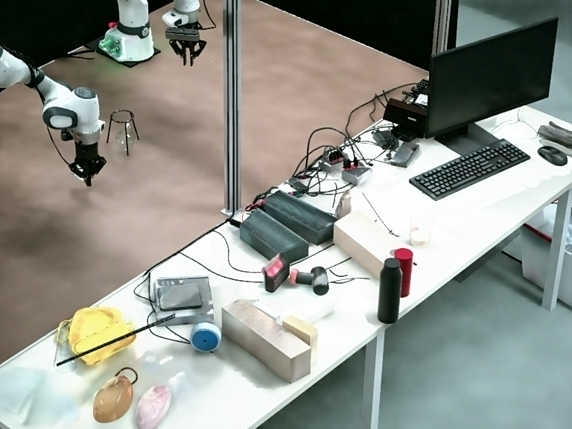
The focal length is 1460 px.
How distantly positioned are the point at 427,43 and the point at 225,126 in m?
1.301

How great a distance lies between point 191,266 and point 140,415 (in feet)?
2.346

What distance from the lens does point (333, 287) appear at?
4.551 m

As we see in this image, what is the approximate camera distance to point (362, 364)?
5.334 metres

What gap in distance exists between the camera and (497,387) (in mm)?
5245

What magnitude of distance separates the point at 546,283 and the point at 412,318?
52.5 centimetres

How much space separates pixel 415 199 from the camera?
194.84 inches

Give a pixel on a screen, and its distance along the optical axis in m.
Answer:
[477, 69], 4.962 m

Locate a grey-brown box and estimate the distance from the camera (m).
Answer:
(258,335), 4.211 m

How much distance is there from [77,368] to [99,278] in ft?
1.349

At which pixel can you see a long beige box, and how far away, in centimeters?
[354,231], 465.7 centimeters

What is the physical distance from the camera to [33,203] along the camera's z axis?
4.881 metres

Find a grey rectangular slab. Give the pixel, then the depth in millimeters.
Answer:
(176, 297), 4422 millimeters

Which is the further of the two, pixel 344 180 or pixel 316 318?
pixel 344 180

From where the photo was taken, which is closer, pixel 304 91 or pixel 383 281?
pixel 383 281

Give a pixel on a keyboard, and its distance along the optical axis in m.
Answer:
(457, 181), 5.007 m

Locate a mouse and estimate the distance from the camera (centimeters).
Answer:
(557, 155), 512.6 centimeters

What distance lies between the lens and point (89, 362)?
165.33 inches

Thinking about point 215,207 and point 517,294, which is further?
point 517,294

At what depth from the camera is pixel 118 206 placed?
4.875m

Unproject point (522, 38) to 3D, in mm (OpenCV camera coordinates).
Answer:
(810, -603, 5005)

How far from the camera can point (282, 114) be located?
5.366 metres

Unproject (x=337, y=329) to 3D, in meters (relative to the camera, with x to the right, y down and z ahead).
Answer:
(0.155, 0.345, 4.388)
